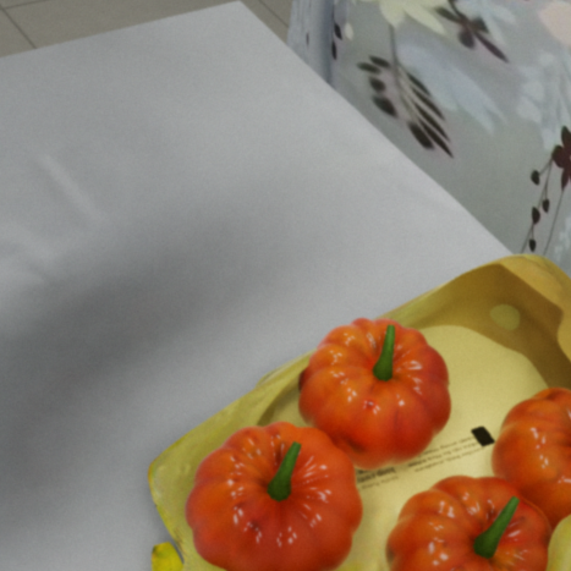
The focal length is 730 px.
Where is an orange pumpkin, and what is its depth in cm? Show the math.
Pixel: (383, 364)
Edges: (320, 342), (433, 438)
Apparent size = √((433 − 320)² + (438 − 342)²) = 148 px
Physical size ≈ 8.2 cm
Distance = focal length × physical size ÷ apparent size = 730 × 8.2 ÷ 148 = 40.4 cm
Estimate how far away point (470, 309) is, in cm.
49.9
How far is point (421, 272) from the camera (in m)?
0.524
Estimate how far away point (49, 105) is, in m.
0.542
